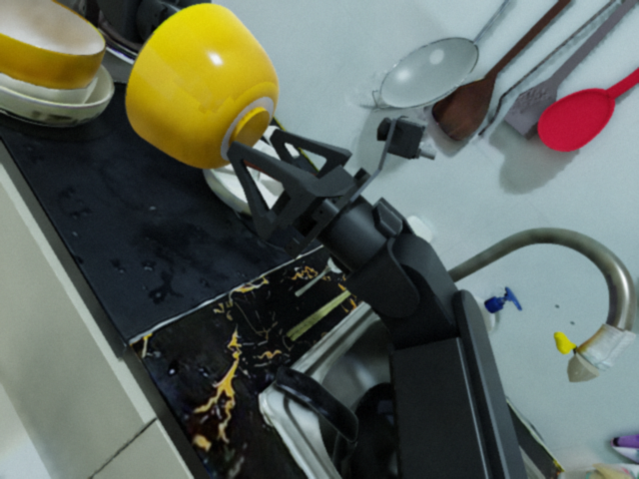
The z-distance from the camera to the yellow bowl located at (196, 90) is 9.2 inches.
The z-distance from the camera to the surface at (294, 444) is 14.3 inches.
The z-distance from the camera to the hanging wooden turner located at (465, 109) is 22.7 inches.
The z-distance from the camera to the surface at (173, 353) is 13.8 inches.
